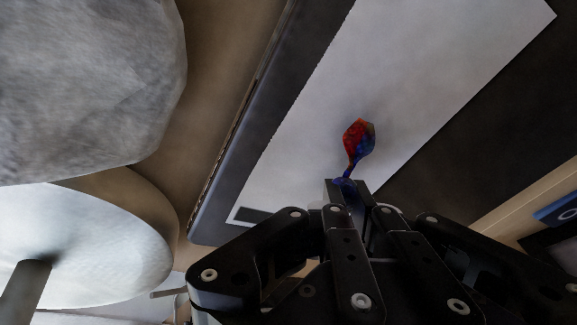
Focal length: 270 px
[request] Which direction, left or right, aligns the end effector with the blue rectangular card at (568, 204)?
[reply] Right
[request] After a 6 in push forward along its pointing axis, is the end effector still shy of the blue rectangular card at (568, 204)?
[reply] No
